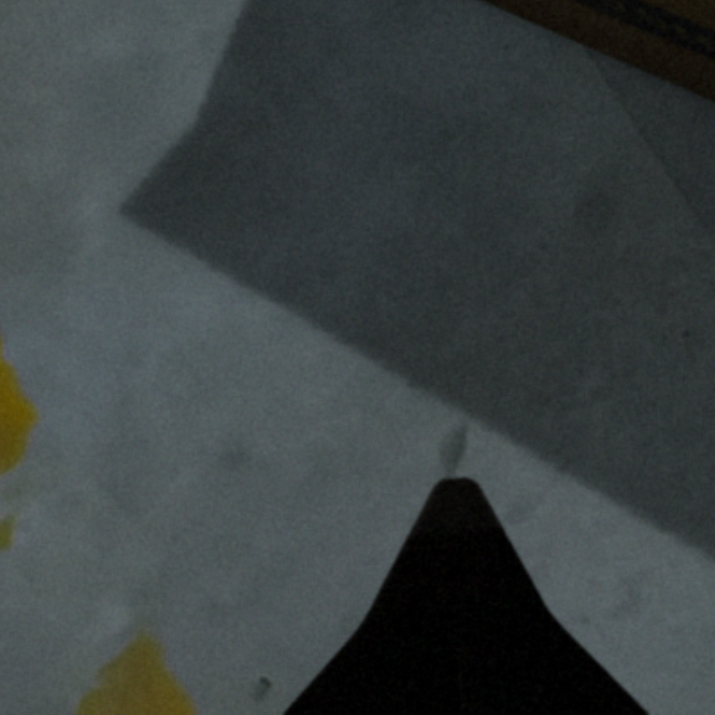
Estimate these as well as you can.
[request] The surface at (609, 6), relative to the gripper: left side or right side?
[reply] Right.
[request] What advance is still needed to bring the fingertips level with the surface at (609, 6)?
[reply] Still 41.4 centimeters.
